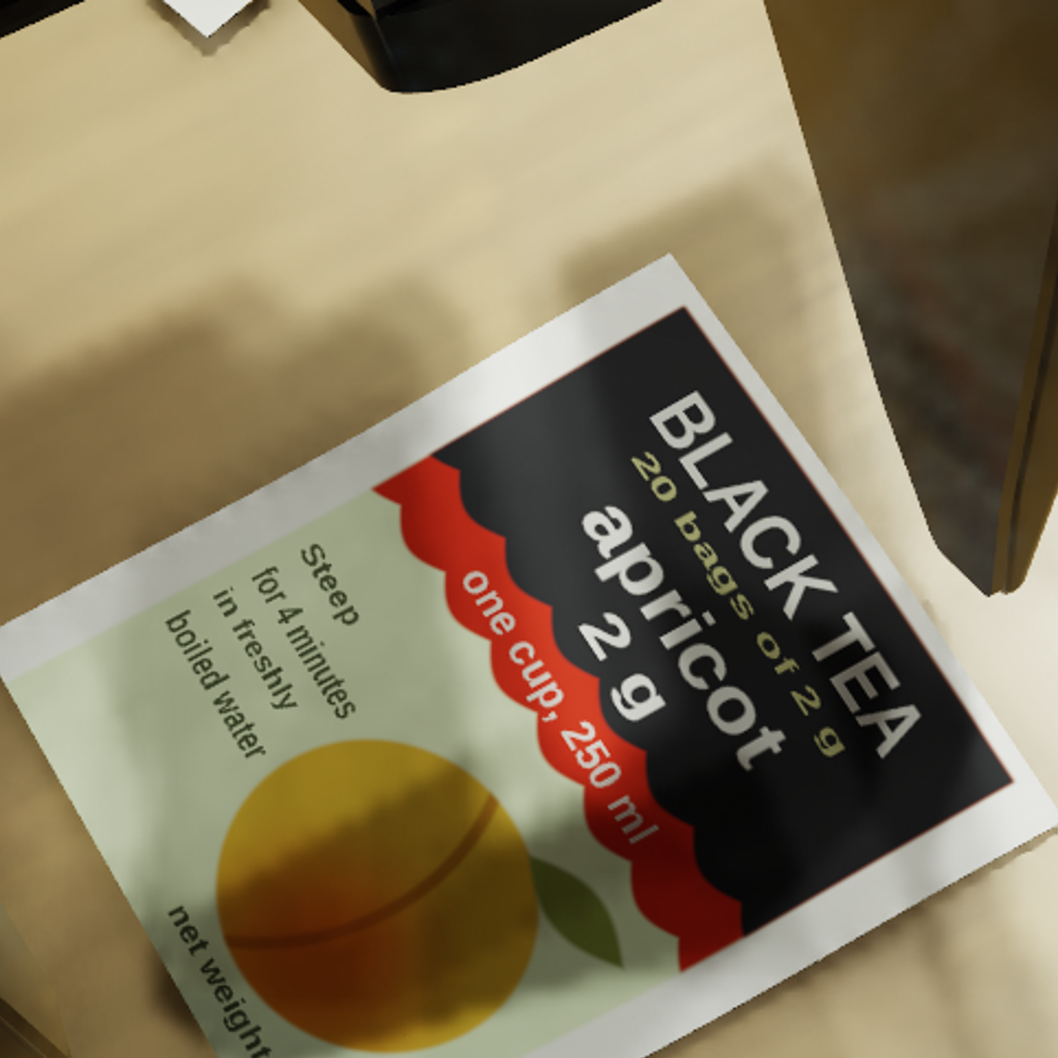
Prompt: will need to grip the tea packet near 468,874, how wide is it
Response: 6.6 cm.

Prompt: How much distance separates the camera from the tea packet near 468,874?
Response: 24.1 cm.

